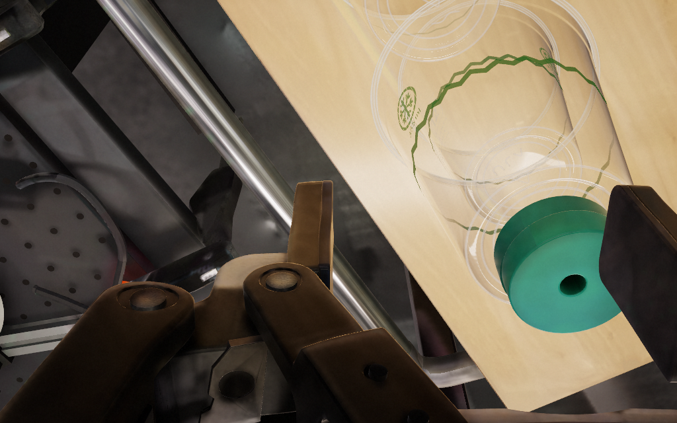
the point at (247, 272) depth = 12 cm.
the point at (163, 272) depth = 59 cm.
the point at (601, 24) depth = 42 cm.
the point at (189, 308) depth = 10 cm.
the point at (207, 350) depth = 11 cm.
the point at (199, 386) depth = 11 cm.
